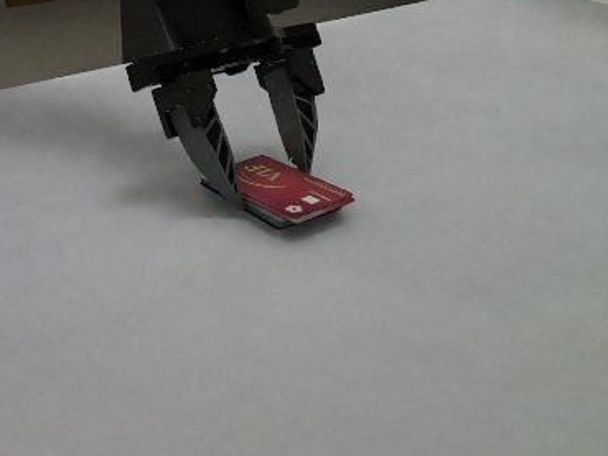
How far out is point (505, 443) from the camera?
1.287 feet

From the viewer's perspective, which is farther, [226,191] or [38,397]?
[226,191]

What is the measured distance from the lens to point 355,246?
0.548 m

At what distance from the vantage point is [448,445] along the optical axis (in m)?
0.389

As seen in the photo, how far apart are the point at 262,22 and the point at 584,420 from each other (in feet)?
0.994

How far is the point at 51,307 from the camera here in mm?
471

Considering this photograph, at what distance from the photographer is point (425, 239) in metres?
0.560

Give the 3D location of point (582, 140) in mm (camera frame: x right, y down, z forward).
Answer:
(219, -69, 723)

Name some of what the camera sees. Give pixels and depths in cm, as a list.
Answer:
- red card (287, 190): 57.6 cm

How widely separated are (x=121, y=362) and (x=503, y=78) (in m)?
0.552

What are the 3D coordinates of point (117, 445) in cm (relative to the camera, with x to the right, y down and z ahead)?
(-7.9, 9.2, 37.8)

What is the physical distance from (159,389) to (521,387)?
0.170 metres

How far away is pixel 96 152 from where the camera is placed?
0.660 metres

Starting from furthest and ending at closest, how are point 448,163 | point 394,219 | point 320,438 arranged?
1. point 448,163
2. point 394,219
3. point 320,438

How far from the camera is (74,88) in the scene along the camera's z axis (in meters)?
0.786

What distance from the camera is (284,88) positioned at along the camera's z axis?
0.600 metres

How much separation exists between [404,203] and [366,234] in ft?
0.182

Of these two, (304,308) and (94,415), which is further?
(304,308)
